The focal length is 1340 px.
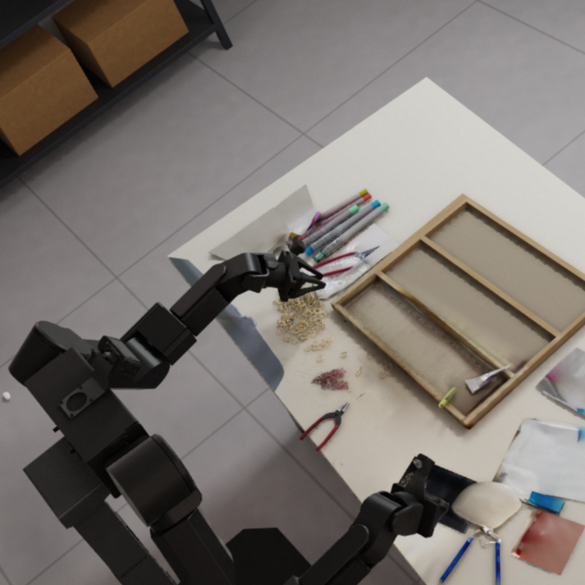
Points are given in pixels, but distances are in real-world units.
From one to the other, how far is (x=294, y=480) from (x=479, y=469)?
3.586 ft

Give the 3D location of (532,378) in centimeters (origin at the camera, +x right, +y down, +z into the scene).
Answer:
(48.0, 17.2, 267.7)

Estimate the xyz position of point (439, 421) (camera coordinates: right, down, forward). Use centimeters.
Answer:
(29.4, 25.8, 268.7)

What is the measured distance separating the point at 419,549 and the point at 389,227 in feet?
2.800

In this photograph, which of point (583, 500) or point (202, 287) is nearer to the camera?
point (583, 500)

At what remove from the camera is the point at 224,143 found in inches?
182.73

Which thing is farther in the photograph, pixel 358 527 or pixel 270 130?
pixel 270 130

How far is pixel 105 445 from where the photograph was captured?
226.9 centimetres

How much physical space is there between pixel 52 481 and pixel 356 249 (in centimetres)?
98.0

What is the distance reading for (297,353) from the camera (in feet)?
9.630

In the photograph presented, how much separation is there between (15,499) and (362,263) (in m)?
1.458

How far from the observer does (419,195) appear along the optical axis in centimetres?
312.4

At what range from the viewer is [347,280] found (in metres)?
3.016

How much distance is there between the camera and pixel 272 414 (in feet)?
12.391

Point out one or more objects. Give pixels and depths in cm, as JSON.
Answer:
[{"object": "white plastic bag", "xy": [568, 467], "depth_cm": 251.5}, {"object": "bubble wrap sheet", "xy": [332, 285], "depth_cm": 301.4}, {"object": "thin grey sheet", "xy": [273, 233], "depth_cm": 319.9}, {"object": "long grey cylinder", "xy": [364, 221], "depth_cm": 310.5}]

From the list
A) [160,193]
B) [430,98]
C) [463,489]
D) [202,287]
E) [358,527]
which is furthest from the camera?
[160,193]

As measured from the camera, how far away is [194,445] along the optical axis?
380.3cm

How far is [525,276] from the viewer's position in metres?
2.846
